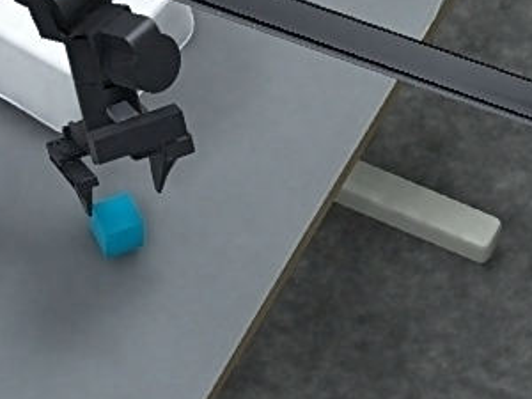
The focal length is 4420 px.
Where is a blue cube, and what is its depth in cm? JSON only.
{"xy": [114, 213], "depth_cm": 432.5}
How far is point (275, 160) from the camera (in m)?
4.425
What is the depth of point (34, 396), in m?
4.235
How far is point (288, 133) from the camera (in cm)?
444.6
